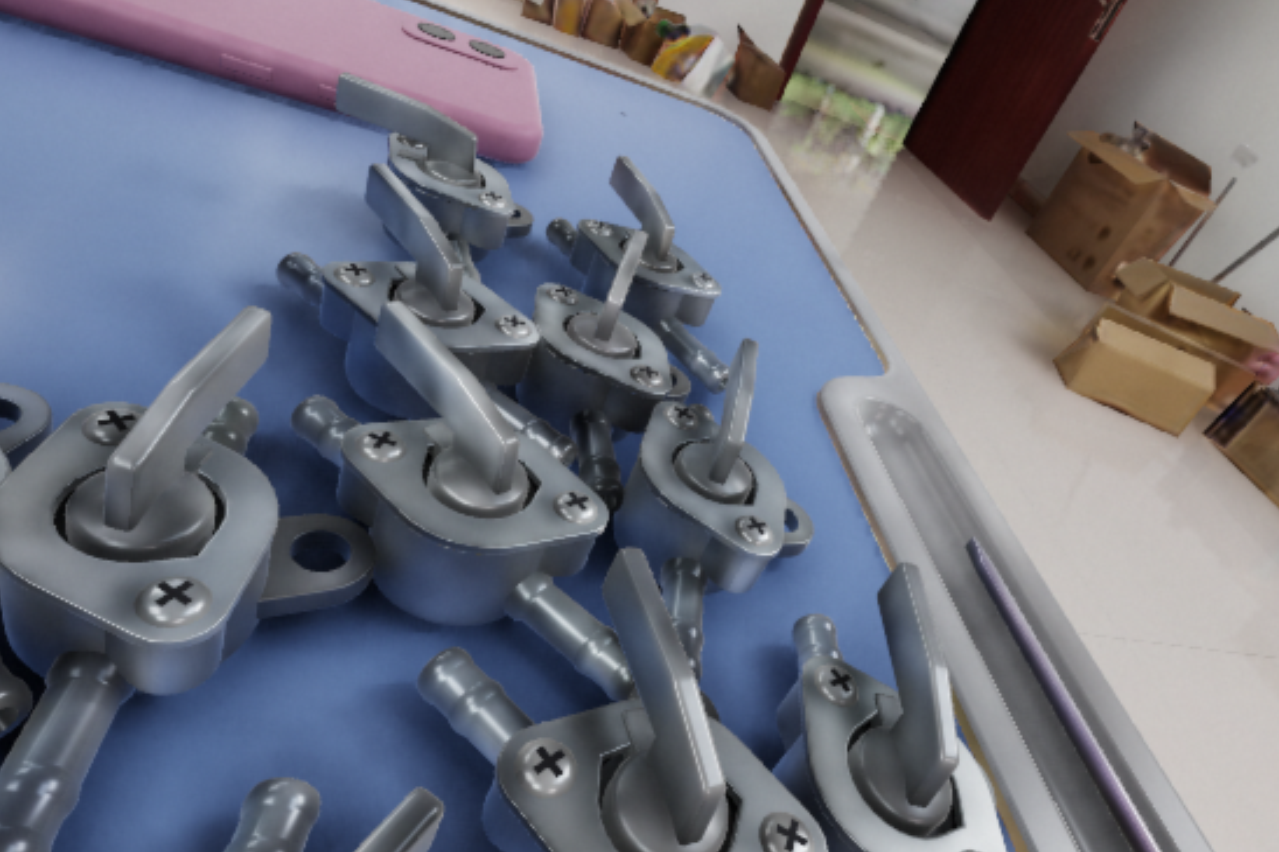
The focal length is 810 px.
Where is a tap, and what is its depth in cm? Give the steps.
Location: (477, 482)
Edges: (399, 608), (551, 455)
Apparent size = √((551 − 399)² + (608 − 455)²) = 216 px
Physical size ≈ 2.5 cm
Depth = focal length × physical size / apparent size = 810 × 2.5 / 216 = 9.4 cm
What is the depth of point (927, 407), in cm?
18.6
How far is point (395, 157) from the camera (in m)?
0.149
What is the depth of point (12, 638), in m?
0.072
